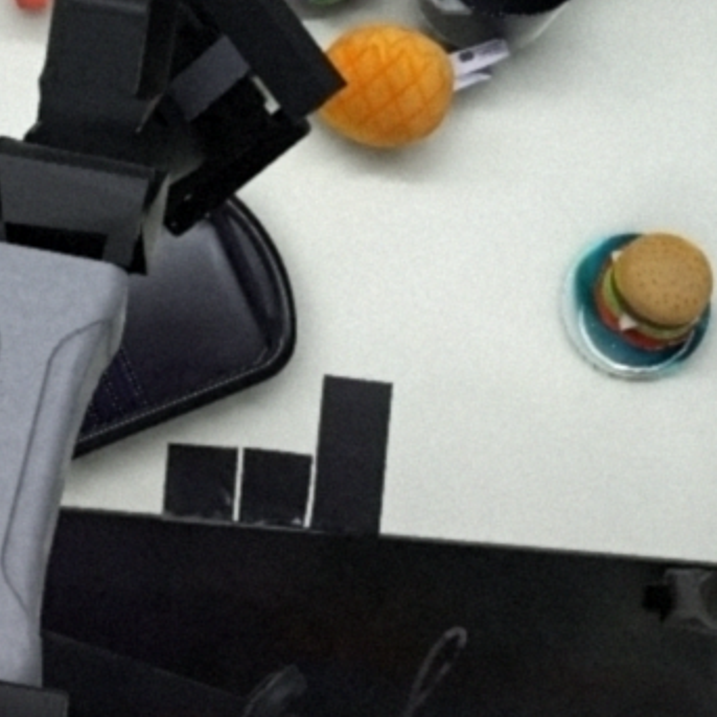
Q1. Give the depth of the spot at pixel (x=636, y=460) relative to the camera. Reply in plain English.
A1. 112.4 centimeters.

Q2. Distance of the spot at pixel (x=521, y=126) relative to the orange plush pineapple near (x=396, y=57)? Reply in plain English.
A2. Close to 13.6 centimeters.

Q3. Who's farther from the camera here, the spot at pixel (x=113, y=258) or the spot at pixel (x=688, y=310)? Reply in plain English.
A3. That would be the spot at pixel (x=688, y=310).

